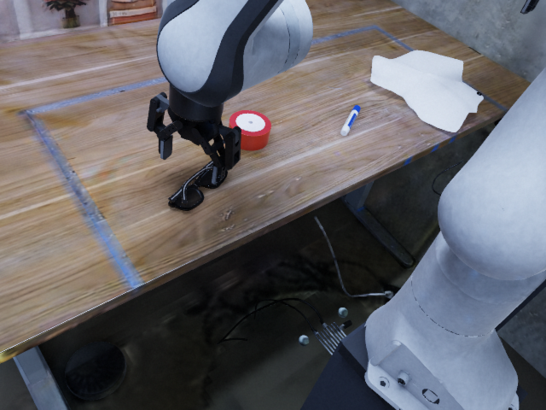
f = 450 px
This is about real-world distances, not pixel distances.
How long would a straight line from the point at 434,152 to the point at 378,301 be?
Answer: 61 cm
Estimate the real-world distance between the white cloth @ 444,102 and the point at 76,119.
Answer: 84 cm
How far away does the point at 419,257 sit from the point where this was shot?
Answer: 194 cm
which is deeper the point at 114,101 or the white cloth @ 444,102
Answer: The white cloth @ 444,102
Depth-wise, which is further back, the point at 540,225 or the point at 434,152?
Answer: The point at 434,152
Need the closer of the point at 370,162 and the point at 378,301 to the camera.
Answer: The point at 370,162
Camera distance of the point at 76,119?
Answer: 89 cm
